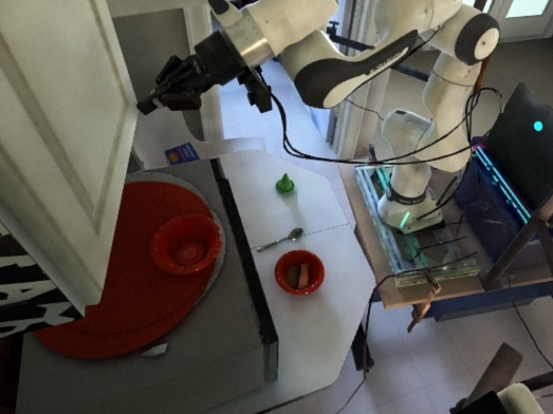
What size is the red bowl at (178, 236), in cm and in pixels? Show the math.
Physical size: about 14.8 cm
Edge pixels: (151, 244), (221, 244)
Size in the image = 221 - 151 = 70 px
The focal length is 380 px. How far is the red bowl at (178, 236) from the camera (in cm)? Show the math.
Depth = focal length * physical size / size in the image = 380 * 14.8 / 70 = 80.3 cm
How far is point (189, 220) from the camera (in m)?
0.88
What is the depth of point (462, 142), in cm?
101.3
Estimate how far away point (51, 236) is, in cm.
32.7
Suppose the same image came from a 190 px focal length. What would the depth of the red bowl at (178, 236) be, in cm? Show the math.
Depth = focal length * physical size / size in the image = 190 * 14.8 / 70 = 40.2 cm
